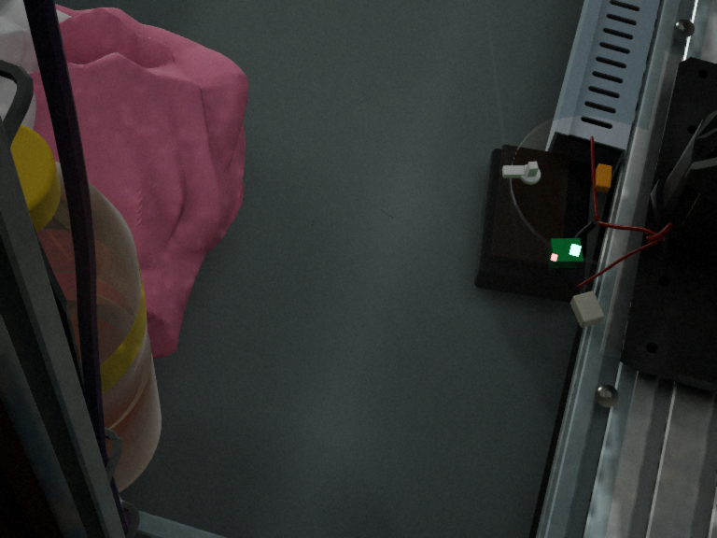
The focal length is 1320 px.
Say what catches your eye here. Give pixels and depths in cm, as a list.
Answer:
- cable (61, 83): 24.3 cm

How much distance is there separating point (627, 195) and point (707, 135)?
3.23 inches

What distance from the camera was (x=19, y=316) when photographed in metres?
0.306

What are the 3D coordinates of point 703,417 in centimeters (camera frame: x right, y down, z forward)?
(17.8, 7.6, 68.1)

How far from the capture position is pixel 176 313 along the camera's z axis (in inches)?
26.00

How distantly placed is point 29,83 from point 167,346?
0.414 metres

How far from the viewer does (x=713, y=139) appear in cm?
65.1

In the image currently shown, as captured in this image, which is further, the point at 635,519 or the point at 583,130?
the point at 583,130

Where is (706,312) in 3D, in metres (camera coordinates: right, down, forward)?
(0.182, 0.023, 0.690)

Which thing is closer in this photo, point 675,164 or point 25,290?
point 25,290

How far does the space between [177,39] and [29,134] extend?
0.296 m

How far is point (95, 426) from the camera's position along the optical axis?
405 millimetres

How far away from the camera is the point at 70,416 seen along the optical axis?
0.357 meters

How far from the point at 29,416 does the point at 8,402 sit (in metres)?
0.020

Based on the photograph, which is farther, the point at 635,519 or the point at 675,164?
the point at 675,164

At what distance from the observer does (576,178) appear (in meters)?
0.774

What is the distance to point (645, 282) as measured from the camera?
695 mm

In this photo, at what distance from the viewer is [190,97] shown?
2.229 ft
